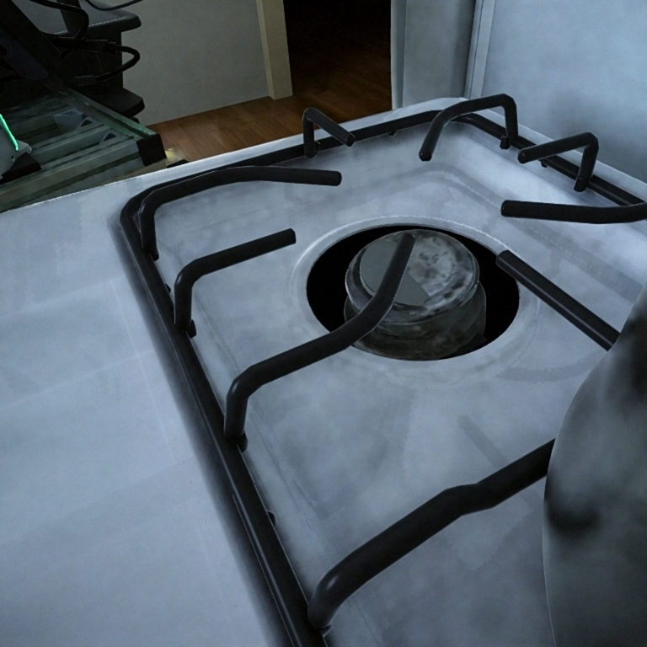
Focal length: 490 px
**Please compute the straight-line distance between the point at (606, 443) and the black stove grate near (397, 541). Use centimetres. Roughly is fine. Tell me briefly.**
5 cm or so.

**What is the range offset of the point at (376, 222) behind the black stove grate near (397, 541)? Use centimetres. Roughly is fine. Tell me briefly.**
17 cm more distance.

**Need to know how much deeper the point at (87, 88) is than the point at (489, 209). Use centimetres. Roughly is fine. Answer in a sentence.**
It's 64 cm deeper.

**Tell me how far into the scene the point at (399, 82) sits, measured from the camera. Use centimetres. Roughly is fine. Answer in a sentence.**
Its depth is about 57 cm.

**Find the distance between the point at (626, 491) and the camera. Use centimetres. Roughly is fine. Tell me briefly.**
7 cm or so.

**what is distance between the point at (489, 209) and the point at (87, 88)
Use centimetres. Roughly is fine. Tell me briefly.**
92 cm

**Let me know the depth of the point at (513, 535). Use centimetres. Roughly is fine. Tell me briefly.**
Around 15 cm.

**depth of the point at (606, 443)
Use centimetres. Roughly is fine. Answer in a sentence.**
I'd say 8 cm.

